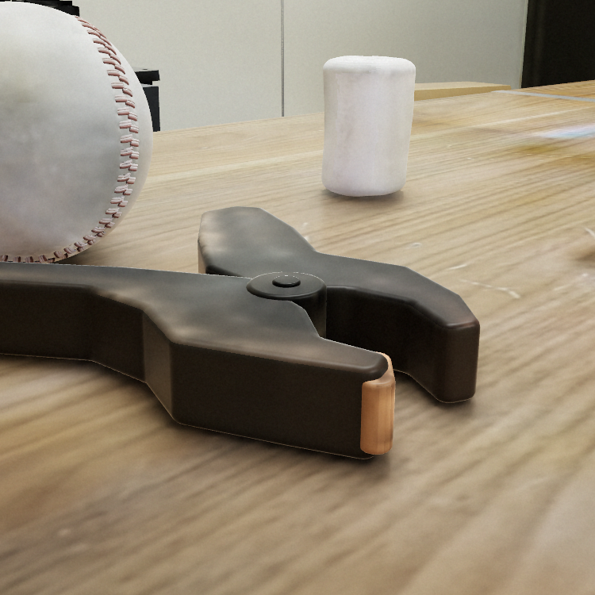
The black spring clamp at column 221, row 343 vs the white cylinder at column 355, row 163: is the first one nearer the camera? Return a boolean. True
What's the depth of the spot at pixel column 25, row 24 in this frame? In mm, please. 211
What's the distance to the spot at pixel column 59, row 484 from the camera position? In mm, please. 139
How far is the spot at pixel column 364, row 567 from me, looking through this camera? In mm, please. 119
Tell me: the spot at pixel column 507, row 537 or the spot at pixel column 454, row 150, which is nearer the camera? spot at pixel column 507, row 537
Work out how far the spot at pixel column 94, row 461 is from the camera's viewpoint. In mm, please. 146
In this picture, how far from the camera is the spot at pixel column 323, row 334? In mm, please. 177
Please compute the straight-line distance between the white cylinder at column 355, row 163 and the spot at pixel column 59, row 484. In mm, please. 208
